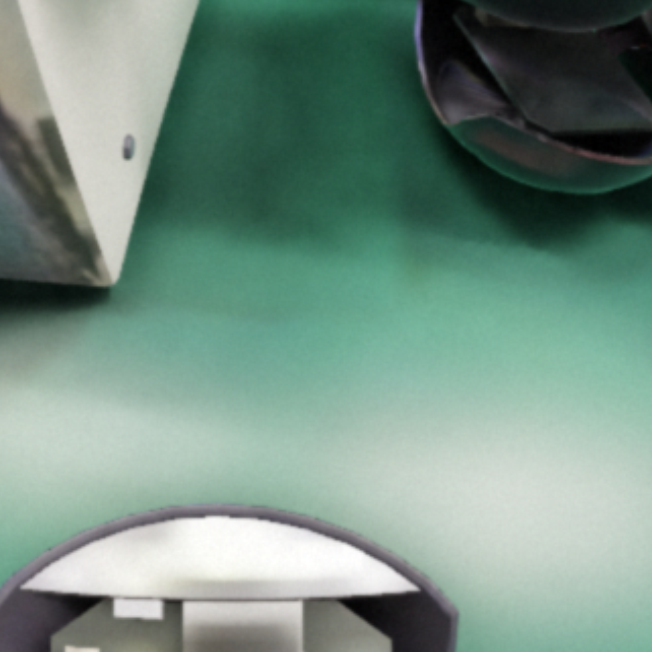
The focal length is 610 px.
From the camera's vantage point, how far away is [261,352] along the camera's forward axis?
0.406 ft

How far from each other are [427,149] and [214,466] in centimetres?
9.8

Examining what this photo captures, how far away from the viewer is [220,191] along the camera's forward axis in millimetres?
142

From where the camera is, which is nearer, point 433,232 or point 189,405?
point 189,405

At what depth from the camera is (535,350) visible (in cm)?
13.1

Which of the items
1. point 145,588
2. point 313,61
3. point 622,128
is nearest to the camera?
point 145,588

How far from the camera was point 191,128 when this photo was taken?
152mm

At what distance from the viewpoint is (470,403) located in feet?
0.406

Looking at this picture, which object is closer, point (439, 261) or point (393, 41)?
point (439, 261)

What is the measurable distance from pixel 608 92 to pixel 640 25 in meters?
0.091

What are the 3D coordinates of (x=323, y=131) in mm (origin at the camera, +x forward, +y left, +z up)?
(156, 0, 51)

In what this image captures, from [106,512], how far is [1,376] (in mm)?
37

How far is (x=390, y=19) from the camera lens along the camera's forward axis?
18.6 centimetres

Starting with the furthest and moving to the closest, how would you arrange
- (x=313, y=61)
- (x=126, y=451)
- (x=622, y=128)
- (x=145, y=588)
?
(x=313, y=61)
(x=622, y=128)
(x=126, y=451)
(x=145, y=588)

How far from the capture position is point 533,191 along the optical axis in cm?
15.4

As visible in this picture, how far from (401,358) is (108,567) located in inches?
2.88

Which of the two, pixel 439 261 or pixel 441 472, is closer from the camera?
pixel 441 472

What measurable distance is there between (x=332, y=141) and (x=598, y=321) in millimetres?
81

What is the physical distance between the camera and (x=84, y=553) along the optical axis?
76mm

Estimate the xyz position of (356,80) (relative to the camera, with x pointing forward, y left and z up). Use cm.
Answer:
(16.8, -1.0, 7.1)

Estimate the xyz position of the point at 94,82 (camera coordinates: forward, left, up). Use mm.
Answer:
(90, 37, 40)

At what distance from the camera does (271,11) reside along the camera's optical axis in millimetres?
181

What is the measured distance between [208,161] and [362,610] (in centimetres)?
10.9
